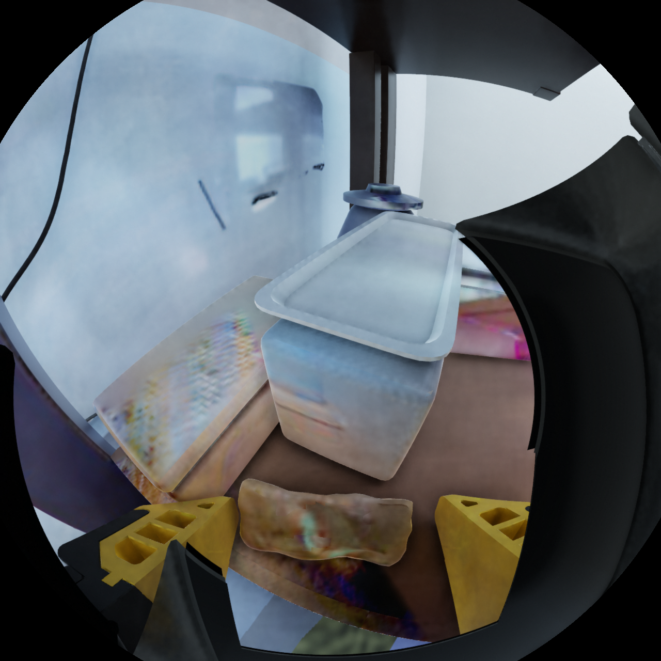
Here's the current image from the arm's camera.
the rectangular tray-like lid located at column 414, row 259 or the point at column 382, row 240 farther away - the point at column 382, row 240
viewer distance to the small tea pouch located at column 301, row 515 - 7.7 centimetres
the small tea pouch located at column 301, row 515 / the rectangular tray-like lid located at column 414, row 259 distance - 12.7 centimetres
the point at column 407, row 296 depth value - 9.7 centimetres
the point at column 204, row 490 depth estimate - 8.1 centimetres
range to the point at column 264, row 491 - 7.9 centimetres
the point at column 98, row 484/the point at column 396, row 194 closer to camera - the point at column 98, row 484
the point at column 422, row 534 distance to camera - 8.2 centimetres
